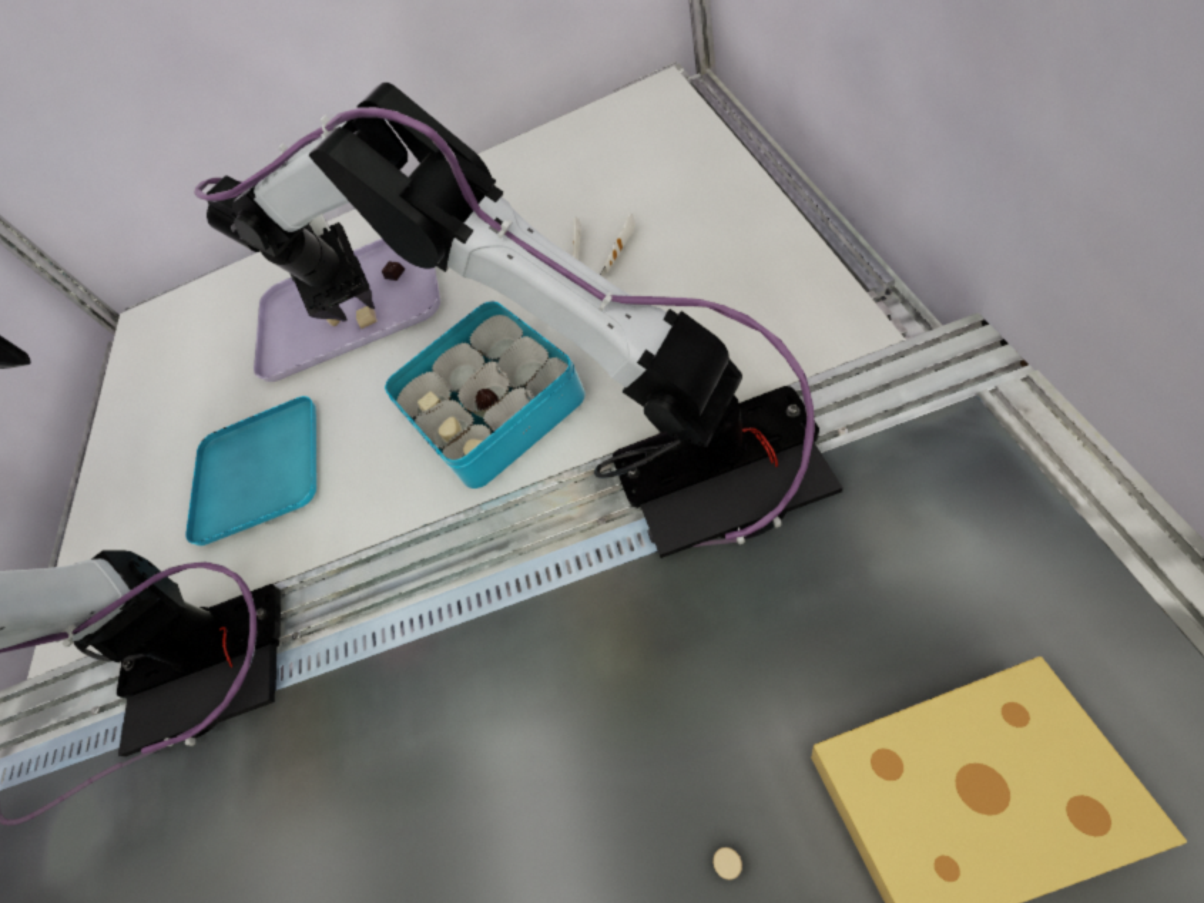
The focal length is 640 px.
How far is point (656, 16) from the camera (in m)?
1.05
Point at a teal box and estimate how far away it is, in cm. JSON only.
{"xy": [572, 389], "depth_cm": 72.5}
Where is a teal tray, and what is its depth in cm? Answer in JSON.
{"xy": [255, 466], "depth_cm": 86.3}
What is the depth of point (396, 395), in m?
0.81
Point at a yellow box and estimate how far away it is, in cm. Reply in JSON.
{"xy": [943, 829], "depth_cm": 40.2}
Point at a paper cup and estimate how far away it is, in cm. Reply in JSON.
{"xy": [486, 333], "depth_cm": 83.5}
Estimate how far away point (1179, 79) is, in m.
0.38
